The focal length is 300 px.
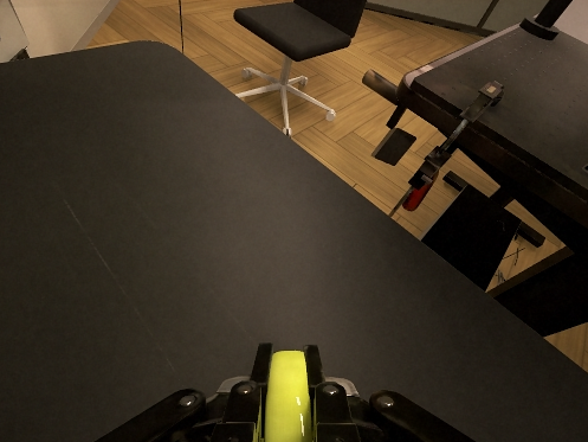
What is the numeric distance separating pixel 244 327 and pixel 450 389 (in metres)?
0.21

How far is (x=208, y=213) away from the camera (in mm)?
355

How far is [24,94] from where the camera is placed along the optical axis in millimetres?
407

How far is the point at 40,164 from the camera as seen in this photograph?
0.35m

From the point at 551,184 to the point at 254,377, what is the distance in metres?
0.36

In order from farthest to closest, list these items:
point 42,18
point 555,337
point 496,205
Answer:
1. point 42,18
2. point 555,337
3. point 496,205

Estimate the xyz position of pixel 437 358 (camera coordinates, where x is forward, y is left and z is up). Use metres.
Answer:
(0.309, -0.145, -0.139)

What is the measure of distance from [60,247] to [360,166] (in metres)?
1.56

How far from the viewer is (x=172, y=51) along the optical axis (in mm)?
553

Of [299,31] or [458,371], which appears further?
[299,31]

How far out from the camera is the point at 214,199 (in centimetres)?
36.9

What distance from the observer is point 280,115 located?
6.008ft

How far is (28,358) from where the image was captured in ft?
0.77

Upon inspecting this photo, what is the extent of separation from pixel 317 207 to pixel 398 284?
0.444 ft

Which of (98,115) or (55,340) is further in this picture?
(98,115)

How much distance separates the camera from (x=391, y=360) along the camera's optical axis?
0.30 metres

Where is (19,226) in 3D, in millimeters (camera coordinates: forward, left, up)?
(296, 269, -6)

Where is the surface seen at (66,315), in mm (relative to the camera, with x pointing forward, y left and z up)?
(259, 194, -81)

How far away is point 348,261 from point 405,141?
0.780 feet

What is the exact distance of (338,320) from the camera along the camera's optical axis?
310 millimetres

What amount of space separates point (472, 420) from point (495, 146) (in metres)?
0.28

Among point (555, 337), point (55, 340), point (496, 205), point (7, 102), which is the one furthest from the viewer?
point (555, 337)

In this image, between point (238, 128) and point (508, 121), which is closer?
point (508, 121)
